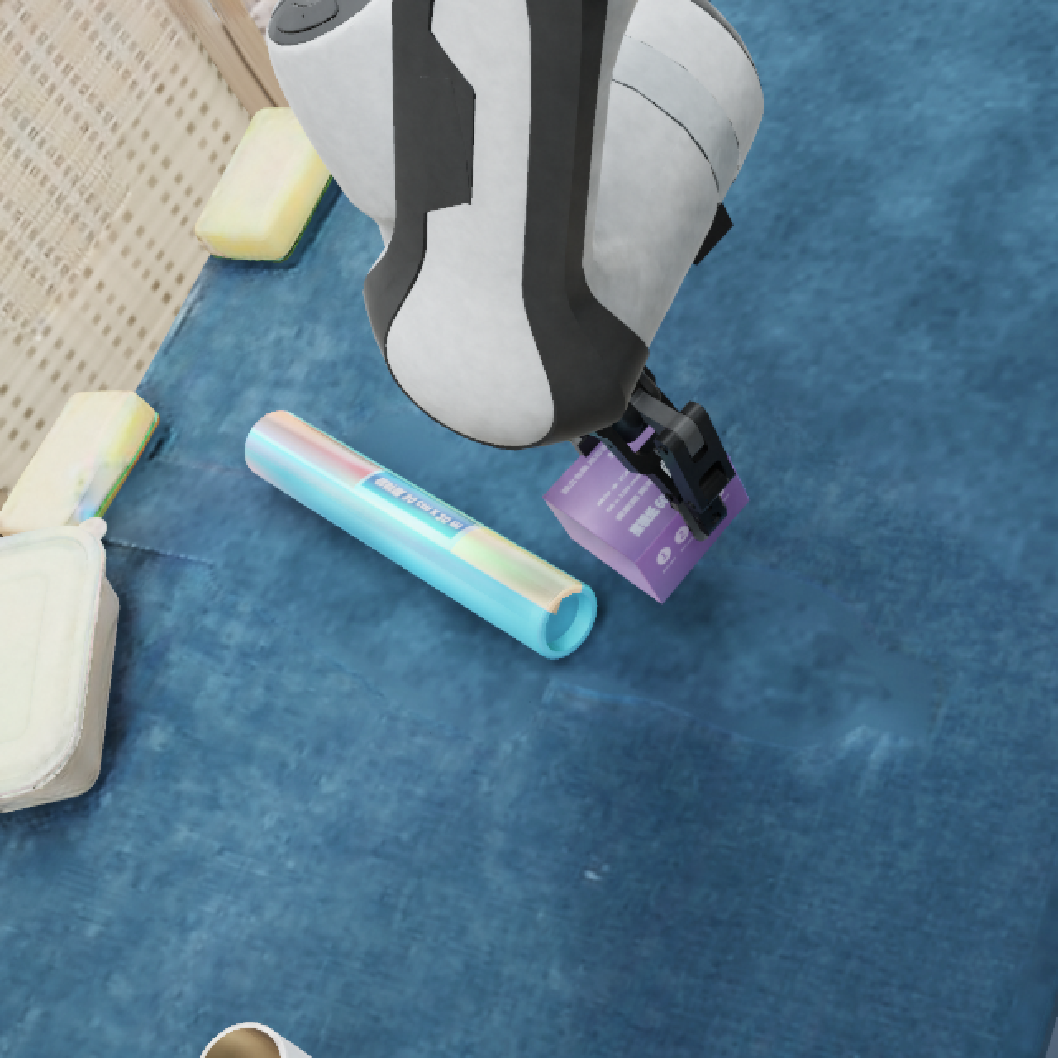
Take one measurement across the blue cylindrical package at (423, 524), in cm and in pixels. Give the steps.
Real size ≈ 4.3 cm
Edges: (400, 565), (438, 499)
Size in pixels = √((438 − 400)² + (565 − 499)²) = 76 px
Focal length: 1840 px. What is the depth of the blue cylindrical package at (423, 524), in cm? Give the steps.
Distance from the camera = focal length × real size ÷ size in pixels = 1840 × 4.3 ÷ 76 = 104.1 cm
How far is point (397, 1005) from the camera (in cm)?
91.4
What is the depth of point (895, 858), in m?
0.848
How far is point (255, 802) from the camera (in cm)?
102.4
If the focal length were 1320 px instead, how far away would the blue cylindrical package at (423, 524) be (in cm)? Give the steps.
Distance from the camera = focal length × real size ÷ size in pixels = 1320 × 4.3 ÷ 76 = 74.7 cm
